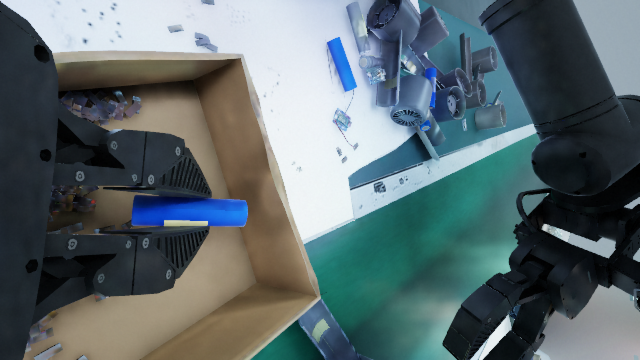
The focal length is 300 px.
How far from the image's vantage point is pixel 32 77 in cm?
6.5

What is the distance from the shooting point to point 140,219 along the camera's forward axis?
180mm

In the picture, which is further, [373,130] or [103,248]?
[373,130]

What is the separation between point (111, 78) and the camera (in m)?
0.202

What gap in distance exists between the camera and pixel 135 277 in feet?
0.409

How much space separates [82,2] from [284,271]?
0.847 feet

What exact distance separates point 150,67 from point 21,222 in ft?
0.533

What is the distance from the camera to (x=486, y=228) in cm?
86.0

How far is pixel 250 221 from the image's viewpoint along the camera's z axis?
280mm

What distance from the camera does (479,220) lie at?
2.697 ft

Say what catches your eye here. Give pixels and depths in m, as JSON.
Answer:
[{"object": "long thin grey bar", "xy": [426, 144], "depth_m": 0.560}]

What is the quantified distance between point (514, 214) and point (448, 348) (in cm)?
96.9

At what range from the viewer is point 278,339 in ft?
1.103

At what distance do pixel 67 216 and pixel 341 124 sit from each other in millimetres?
304

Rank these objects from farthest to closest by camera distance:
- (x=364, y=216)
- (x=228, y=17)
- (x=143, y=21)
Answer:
1. (x=364, y=216)
2. (x=228, y=17)
3. (x=143, y=21)

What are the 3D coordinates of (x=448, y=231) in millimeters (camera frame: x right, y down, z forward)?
(286, 115, 674)

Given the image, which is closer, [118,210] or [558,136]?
[118,210]

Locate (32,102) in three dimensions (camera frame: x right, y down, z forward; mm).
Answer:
(-62, -17, 65)
